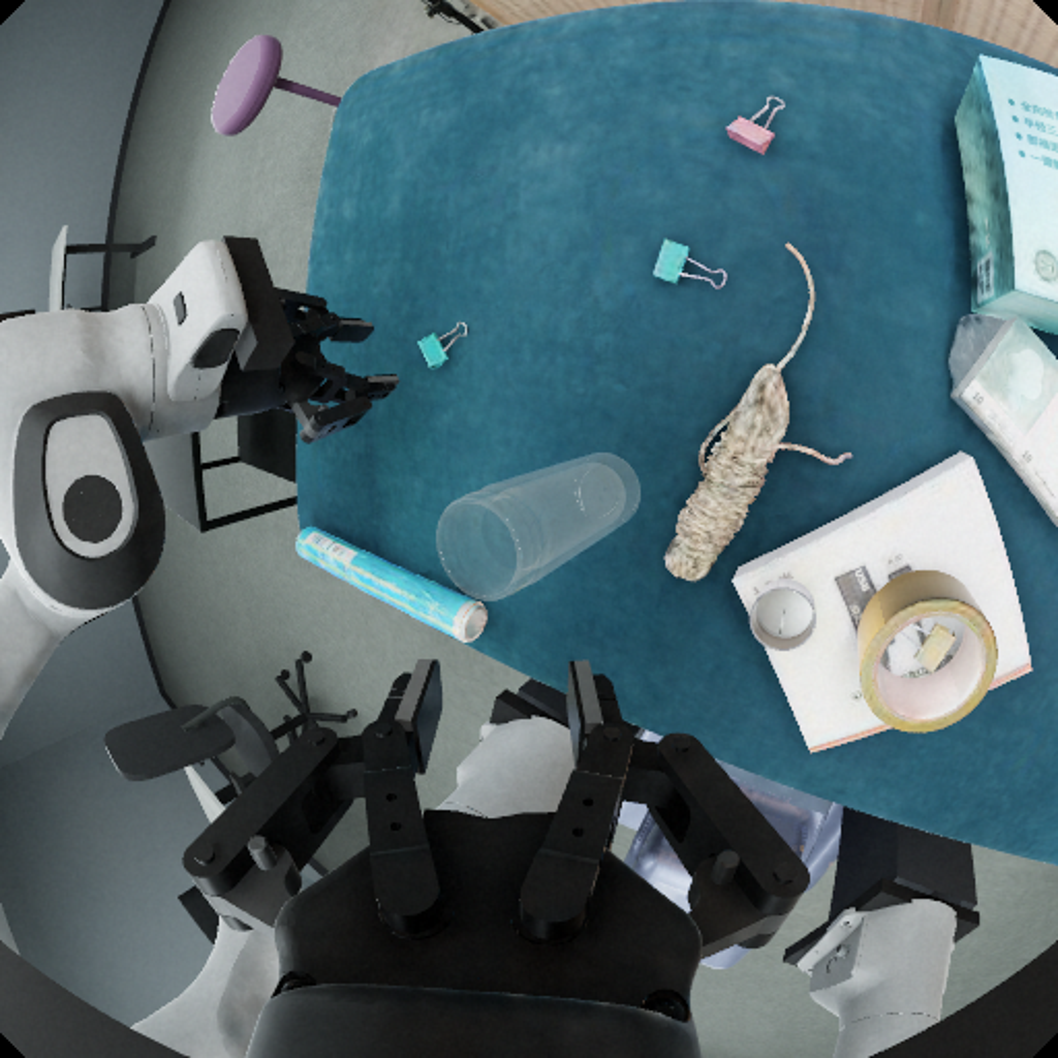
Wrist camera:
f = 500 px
[INFO] estimated width of the clear tumbler: 6.2 centimetres
[INFO] sensor-to-clear tumbler distance: 26.6 centimetres
[INFO] shallower of the blue plastic wrapped roll at (412, 600) and the tape roll at (949, 701): the tape roll
